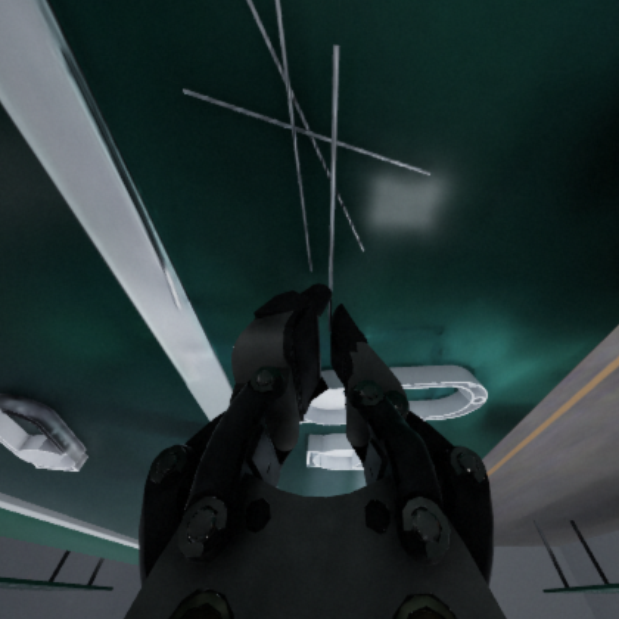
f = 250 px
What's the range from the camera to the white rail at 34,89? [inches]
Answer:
4.1 inches
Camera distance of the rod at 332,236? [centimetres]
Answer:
9.3 centimetres
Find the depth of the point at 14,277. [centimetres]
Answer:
18.2 centimetres
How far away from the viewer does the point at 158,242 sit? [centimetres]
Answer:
14.3 centimetres
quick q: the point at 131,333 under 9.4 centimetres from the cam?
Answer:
Nope
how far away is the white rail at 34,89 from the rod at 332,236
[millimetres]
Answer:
128 millimetres
